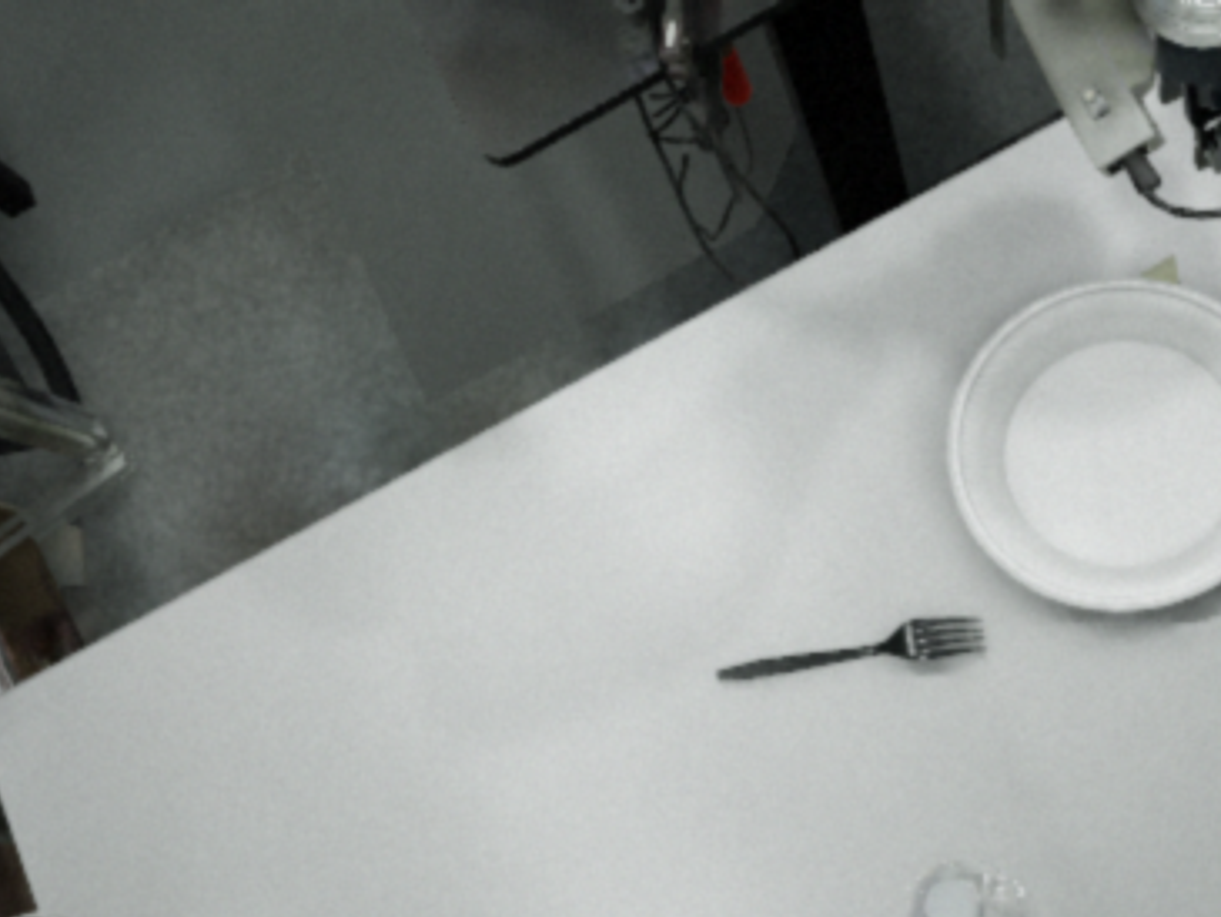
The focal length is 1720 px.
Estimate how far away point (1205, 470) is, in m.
1.124
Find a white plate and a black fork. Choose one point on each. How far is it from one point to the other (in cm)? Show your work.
White plate: at (1052, 450), depth: about 114.7 cm
Black fork: at (911, 630), depth: about 112.7 cm
Gap across the image: about 15.3 cm
Depth gap = 114.7 - 112.7 = 2.0 cm
Total distance = sqrt(gap across the image^2 + depth gap^2) = sqrt(15.3^2 + 2.0^2) = 15.4 cm
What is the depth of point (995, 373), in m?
1.146
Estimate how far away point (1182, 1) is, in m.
0.906
